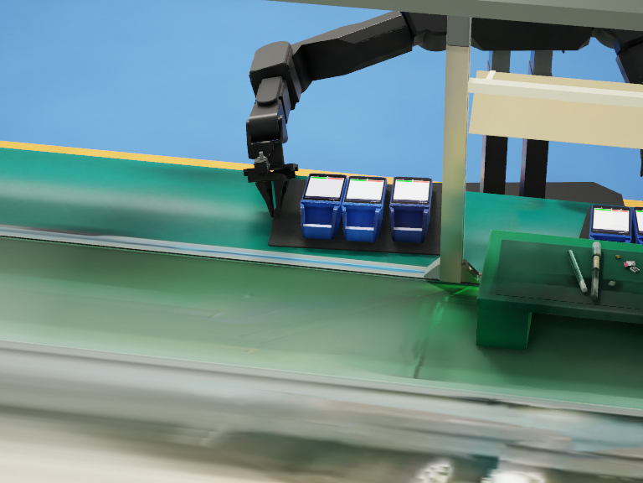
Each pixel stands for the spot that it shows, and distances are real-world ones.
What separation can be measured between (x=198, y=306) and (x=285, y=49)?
0.736 meters

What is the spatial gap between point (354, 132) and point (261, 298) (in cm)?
203.4

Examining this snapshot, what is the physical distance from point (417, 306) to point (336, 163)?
6.185 feet

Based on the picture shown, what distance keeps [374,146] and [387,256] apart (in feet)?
5.957

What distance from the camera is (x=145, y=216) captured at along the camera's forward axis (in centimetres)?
416.9

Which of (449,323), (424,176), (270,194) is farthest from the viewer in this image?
(424,176)

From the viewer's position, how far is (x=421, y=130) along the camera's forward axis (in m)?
5.917

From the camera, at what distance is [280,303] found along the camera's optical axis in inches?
154.01

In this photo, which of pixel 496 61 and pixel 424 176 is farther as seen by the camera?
pixel 424 176

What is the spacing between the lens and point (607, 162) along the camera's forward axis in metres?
5.767

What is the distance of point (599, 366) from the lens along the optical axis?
12.281ft

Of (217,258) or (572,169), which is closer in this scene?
(217,258)

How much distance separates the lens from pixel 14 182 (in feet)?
14.048

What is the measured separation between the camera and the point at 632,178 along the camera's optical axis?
18.679 ft

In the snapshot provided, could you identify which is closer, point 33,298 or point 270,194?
point 33,298

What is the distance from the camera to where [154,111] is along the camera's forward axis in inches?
236.40

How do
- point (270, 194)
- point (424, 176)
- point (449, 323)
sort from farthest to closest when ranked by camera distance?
point (424, 176), point (270, 194), point (449, 323)

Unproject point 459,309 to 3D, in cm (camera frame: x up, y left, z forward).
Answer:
(-12.7, -25.9, 389.7)

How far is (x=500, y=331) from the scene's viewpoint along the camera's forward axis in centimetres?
376.7

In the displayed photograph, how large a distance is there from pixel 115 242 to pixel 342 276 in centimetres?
45.9

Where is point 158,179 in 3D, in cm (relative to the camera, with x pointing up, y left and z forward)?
(12.9, 33.7, 429.5)

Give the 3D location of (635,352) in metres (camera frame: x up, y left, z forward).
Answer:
(-0.202, -0.571, 3.779)

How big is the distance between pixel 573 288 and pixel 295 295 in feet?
1.750
